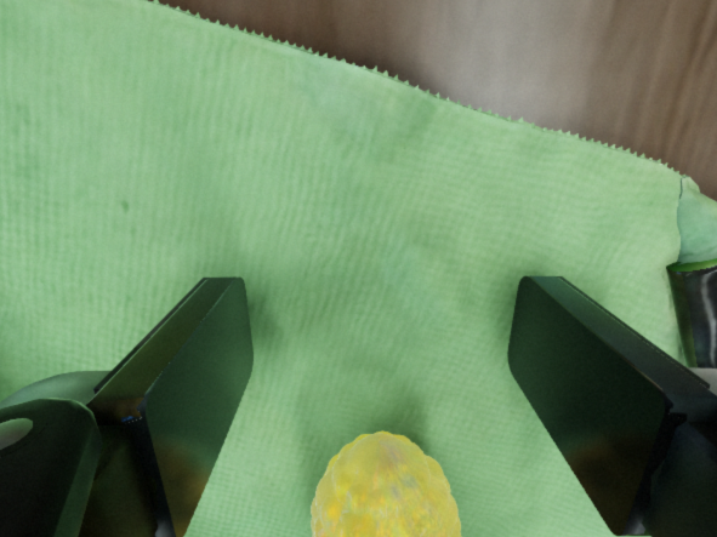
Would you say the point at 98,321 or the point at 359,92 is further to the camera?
the point at 98,321

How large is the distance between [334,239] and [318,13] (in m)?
0.039

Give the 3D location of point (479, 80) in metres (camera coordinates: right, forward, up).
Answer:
(0.021, 0.067, 0.033)

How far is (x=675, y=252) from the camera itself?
0.076m

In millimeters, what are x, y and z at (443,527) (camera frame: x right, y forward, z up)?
(16, 71, -48)

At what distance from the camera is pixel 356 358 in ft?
0.283

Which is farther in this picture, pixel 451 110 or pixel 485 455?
pixel 485 455

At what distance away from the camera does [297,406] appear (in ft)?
0.299

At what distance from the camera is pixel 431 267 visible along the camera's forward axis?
0.250 feet

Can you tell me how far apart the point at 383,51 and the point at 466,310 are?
0.172ft

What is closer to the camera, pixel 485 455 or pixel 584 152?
pixel 584 152

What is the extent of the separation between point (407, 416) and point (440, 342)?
2.2 centimetres

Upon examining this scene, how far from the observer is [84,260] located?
0.079 metres

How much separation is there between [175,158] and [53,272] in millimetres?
38

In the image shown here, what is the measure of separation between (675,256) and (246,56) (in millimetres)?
90

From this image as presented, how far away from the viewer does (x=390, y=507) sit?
2.67 inches

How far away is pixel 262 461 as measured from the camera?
0.320 feet

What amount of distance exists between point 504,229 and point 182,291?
6.8 centimetres

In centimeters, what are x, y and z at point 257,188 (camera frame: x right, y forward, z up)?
(-1.9, 7.3, 1.5)

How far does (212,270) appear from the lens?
79mm

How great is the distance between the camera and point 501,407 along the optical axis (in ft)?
0.297
